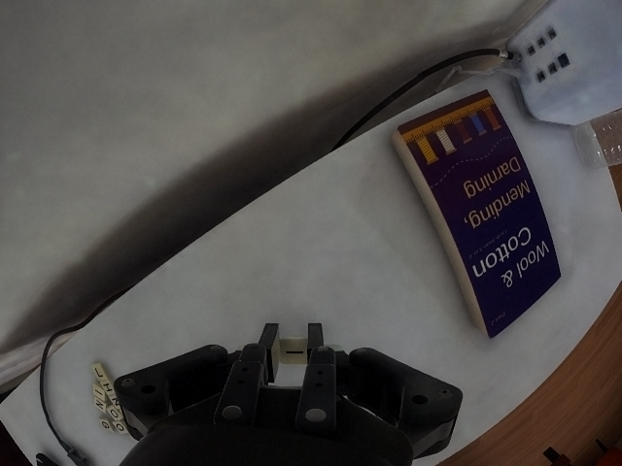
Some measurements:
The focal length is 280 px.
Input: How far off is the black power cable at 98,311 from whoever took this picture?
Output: 10.2 inches.
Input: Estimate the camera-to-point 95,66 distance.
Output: 2.9 inches.
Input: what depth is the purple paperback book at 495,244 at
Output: 7.3 inches.
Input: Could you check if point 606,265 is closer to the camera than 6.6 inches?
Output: No.
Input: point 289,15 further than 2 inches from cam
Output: Yes.
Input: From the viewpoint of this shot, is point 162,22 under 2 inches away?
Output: No.
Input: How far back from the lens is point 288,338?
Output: 6.6 inches.
